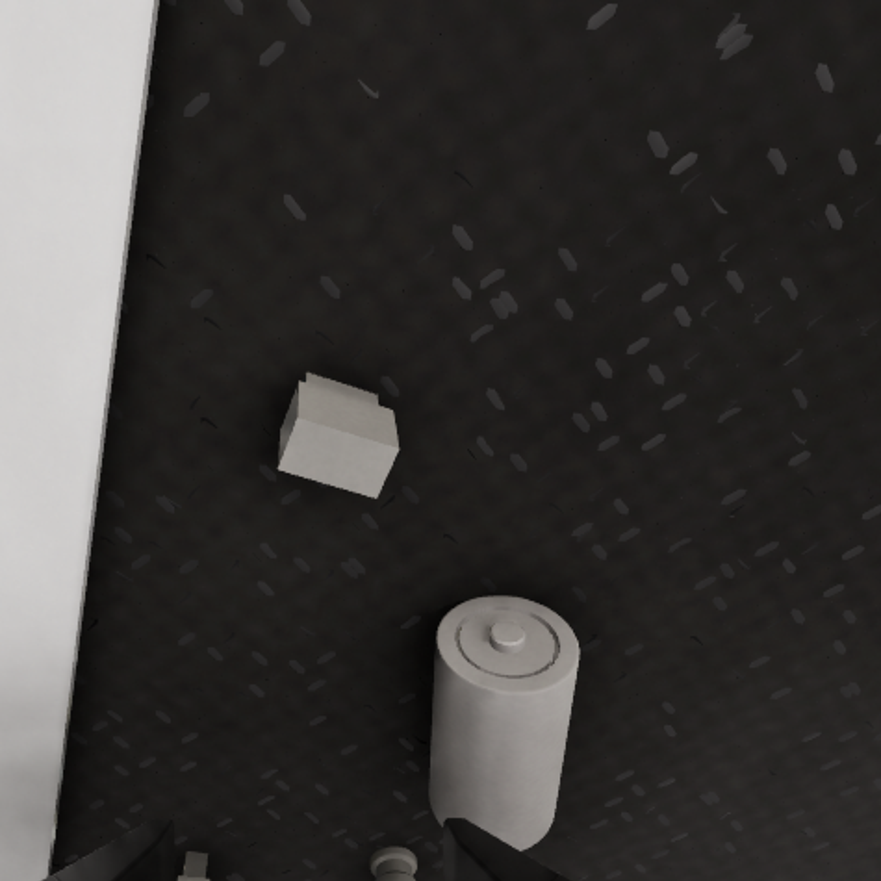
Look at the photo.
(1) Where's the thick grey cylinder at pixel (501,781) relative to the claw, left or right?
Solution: To center on the thick grey cylinder at pixel (501,781), the arm must translate right.
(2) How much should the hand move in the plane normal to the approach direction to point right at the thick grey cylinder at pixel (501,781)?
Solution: To line the gripper up with the thick grey cylinder at pixel (501,781) in its own frame, it should move 45 millimeters right and 11 millimeters down.
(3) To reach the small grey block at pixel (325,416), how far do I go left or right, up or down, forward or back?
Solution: The three-part move needed to put the fingertips on the small grey block at pixel (325,416) is 3 millimeters right, 79 millimeters up and 16 millimeters forward.
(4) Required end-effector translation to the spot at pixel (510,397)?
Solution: To bring the fingertips to the spot at pixel (510,397), the gripper must move 44 millimeters right, 80 millimeters up and 38 millimeters forward.
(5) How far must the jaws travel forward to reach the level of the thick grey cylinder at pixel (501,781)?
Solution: The gripper's remaining advance to be level with the thick grey cylinder at pixel (501,781) is 37 millimeters.
